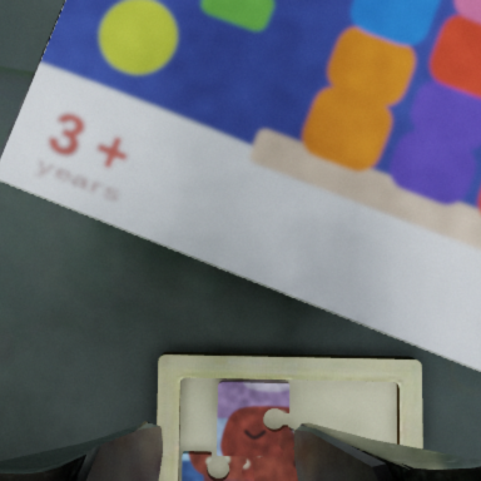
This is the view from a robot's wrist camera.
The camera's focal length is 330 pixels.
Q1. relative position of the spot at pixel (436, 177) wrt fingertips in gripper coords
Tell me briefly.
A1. 5.5 cm right, 7.1 cm up and 0.9 cm forward.

